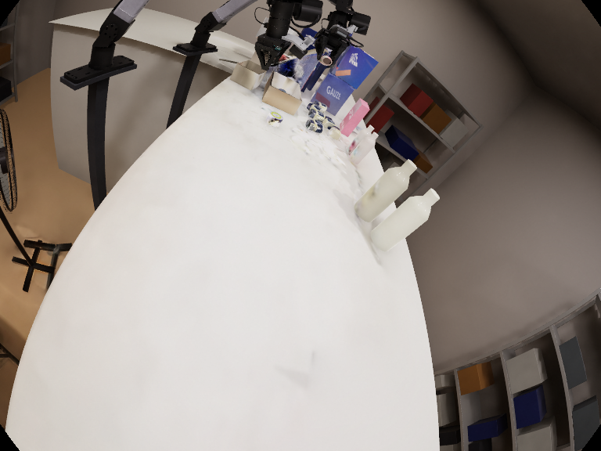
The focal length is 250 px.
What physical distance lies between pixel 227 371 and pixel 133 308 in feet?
0.411

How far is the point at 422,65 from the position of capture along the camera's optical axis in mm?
1590

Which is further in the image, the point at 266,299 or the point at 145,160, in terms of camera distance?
the point at 145,160

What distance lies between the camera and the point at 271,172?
0.489 meters

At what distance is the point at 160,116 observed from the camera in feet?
3.528

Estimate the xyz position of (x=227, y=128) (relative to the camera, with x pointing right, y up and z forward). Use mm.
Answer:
(-163, 217, 508)

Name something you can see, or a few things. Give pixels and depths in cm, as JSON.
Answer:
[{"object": "white bottle", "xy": [396, 233], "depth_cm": 48.6}, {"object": "pink box", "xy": [350, 120], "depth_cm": 80.1}, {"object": "blue carton", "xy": [353, 58], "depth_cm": 75.7}, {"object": "open cardboard box", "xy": [285, 83], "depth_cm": 80.6}, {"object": "small beige carton", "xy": [250, 70], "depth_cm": 65.3}]

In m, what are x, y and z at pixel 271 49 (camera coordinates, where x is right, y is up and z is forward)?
(-0.075, 0.447, 0.519)

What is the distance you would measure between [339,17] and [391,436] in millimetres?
1022

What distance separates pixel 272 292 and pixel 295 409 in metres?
0.160

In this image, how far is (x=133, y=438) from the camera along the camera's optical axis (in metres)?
0.136

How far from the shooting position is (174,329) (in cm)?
23.2

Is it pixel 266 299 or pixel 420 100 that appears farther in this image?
pixel 420 100

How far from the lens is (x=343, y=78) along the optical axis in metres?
0.822

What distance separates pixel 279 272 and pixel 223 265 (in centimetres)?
8.4

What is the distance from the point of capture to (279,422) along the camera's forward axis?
0.221m

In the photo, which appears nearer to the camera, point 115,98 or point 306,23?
point 115,98

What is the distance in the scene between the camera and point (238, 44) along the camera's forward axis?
4.238ft
